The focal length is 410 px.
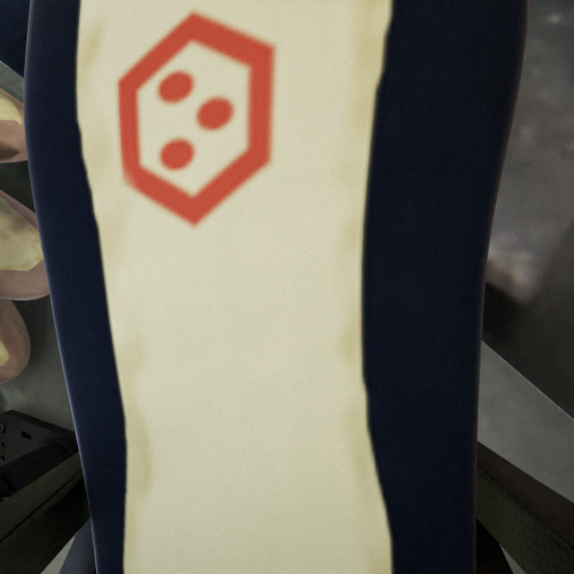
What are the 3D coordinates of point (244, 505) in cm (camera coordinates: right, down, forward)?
(-0.6, 3.2, 6.0)

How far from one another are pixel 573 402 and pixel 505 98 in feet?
0.629

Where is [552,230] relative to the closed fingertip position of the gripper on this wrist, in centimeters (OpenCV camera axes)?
(12.6, -6.5, 9.4)

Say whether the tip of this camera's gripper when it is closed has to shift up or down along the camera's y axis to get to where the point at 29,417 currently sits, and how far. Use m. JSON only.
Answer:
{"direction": "down", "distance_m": 0.098}

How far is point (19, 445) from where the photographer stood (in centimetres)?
41.9

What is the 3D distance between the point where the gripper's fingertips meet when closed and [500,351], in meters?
0.151

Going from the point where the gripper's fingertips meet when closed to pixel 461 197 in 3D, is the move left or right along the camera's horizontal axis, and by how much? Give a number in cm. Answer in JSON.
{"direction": "right", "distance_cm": 2.5}

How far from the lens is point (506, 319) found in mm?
200

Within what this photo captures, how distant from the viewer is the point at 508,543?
6.3 cm

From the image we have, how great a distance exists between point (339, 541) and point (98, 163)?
0.068 meters

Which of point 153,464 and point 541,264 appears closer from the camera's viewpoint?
point 153,464

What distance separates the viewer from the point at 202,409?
0.202 feet

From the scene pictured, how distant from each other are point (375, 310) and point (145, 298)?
0.035 m

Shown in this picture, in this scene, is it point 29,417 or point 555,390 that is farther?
point 29,417

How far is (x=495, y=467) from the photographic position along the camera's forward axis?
0.240 feet

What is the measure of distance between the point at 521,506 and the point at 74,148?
0.090m

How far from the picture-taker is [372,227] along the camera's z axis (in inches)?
2.18

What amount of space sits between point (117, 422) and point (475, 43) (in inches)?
3.00

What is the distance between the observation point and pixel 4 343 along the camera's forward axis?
387 mm

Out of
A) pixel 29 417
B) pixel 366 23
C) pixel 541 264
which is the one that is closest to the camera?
pixel 366 23

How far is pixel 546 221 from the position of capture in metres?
0.191

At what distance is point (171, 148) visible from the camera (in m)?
0.062

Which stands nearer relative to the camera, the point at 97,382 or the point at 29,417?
the point at 97,382

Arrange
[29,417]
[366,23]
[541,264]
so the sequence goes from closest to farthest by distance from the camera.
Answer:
[366,23] < [541,264] < [29,417]

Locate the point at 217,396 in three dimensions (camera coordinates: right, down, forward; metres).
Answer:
(-0.010, 0.016, 0.061)

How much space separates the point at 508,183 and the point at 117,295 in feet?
0.636

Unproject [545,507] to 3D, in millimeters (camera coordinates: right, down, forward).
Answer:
(39, 33, 61)
